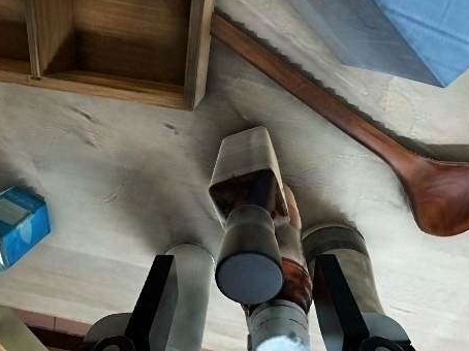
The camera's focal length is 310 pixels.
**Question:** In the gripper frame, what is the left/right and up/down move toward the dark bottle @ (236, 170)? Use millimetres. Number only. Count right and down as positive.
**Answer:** [-5, -18]

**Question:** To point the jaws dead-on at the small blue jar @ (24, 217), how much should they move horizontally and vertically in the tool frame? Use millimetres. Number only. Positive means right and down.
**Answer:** [-180, +48]

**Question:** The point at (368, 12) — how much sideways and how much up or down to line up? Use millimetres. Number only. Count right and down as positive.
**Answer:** [+44, -96]

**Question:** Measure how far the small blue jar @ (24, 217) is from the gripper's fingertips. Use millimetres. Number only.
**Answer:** 221

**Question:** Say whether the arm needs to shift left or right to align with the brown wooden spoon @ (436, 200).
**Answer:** right

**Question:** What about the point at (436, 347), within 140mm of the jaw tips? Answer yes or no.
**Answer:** No.

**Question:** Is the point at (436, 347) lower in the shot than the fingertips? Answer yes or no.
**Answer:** Yes.

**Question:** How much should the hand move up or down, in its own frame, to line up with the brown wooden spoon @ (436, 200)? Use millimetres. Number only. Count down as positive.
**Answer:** +40

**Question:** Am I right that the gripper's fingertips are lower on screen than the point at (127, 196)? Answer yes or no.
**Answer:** Yes.

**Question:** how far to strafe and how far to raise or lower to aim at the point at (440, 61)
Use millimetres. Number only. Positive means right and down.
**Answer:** [+66, -81]

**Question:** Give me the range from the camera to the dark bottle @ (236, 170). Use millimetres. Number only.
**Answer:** 179

